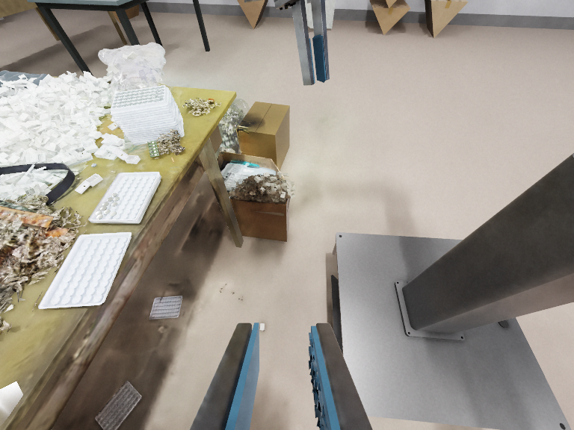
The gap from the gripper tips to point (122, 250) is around 42 centimeters.
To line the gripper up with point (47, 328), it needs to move 35 centimeters left.
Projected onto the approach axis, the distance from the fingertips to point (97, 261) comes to 29 centimeters.
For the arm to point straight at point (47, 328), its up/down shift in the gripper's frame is 13 centimeters down.
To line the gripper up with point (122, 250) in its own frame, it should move 29 centimeters left and 3 centimeters down.
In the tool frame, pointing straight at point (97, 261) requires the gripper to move down.
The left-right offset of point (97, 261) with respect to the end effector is 33 centimeters left.
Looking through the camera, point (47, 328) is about 32 centimeters away.
